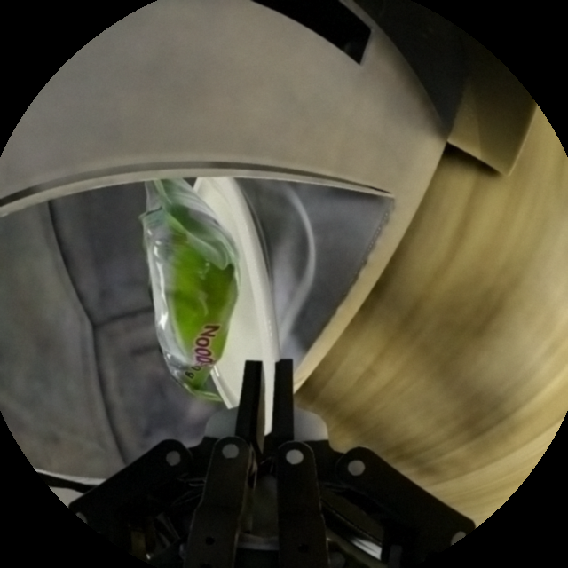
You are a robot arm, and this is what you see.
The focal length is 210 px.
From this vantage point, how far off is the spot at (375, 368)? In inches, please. 5.5 inches
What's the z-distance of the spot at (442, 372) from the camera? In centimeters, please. 9.8 centimeters
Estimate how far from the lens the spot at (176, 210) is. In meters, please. 0.078 meters
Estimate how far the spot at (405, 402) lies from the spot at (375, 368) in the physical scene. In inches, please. 1.4 inches
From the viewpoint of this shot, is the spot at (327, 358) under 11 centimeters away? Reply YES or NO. NO
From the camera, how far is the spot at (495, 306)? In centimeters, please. 7.0 centimeters
